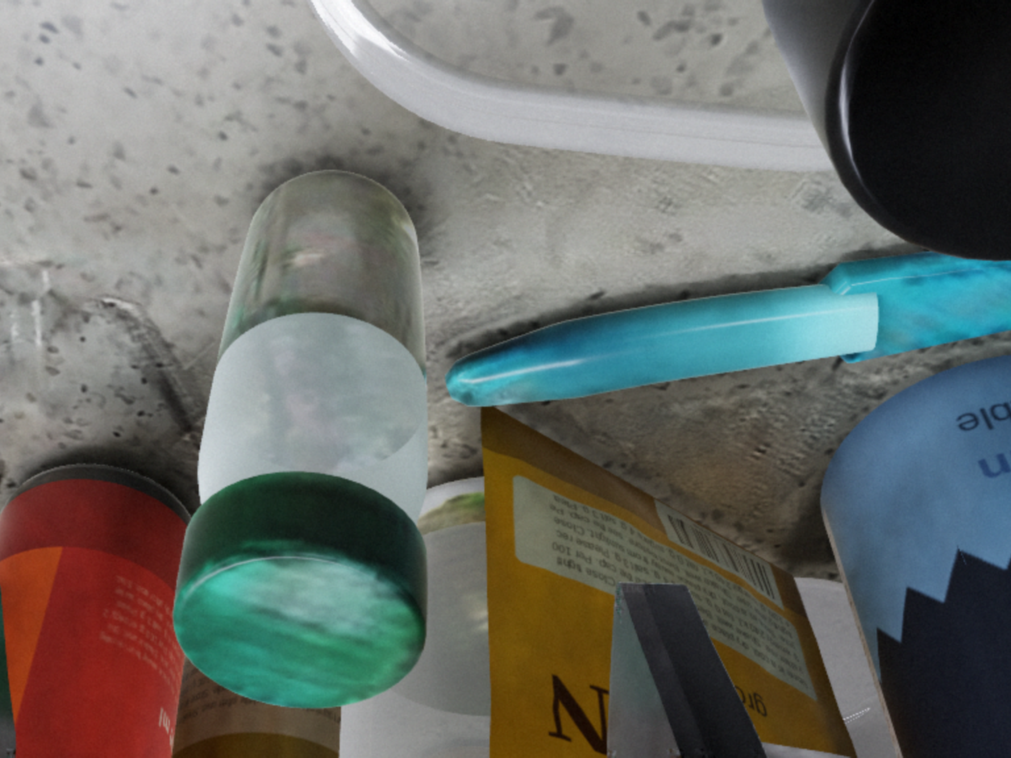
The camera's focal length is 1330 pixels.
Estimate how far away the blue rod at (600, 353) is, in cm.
29.6
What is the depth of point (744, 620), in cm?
33.0
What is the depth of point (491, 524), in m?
0.302
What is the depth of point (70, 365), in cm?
33.0
